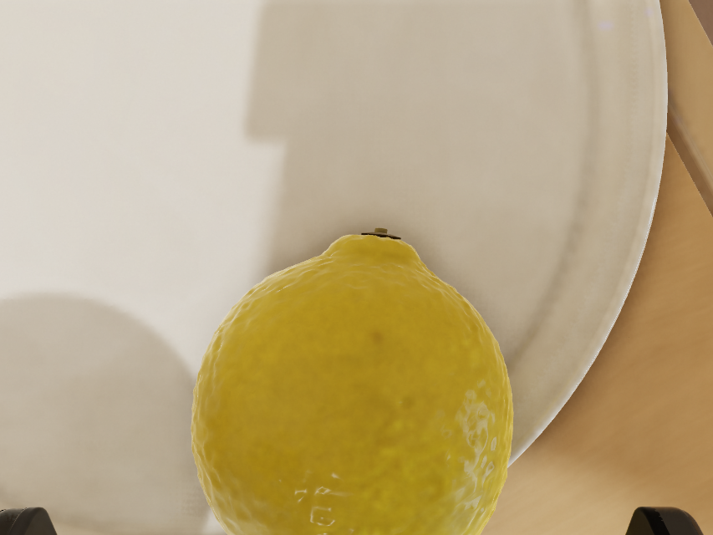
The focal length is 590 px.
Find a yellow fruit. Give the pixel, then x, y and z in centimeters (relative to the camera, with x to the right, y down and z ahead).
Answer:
[415,444], at (1.0, 3.0, 9.9)

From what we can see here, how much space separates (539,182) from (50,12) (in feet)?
0.467

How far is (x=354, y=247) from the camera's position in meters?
0.121

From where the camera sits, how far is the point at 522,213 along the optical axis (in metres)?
0.165

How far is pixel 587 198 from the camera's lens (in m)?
0.164

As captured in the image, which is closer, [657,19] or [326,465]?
[326,465]

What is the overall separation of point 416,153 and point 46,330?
117 millimetres

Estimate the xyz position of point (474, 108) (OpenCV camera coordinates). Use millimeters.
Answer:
(33, -44, 163)

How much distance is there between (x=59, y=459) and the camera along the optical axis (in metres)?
0.170

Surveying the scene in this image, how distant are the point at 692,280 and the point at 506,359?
0.062m

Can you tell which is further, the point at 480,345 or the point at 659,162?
the point at 659,162

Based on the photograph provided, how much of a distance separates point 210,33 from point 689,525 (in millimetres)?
154

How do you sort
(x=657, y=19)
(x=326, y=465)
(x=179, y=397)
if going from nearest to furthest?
1. (x=326, y=465)
2. (x=657, y=19)
3. (x=179, y=397)

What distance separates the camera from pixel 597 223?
16.1 cm

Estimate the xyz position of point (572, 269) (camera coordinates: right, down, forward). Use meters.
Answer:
(0.060, 0.001, 0.164)

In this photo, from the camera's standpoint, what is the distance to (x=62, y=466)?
170 millimetres

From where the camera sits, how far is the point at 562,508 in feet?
0.597

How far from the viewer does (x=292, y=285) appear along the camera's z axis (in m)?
0.113
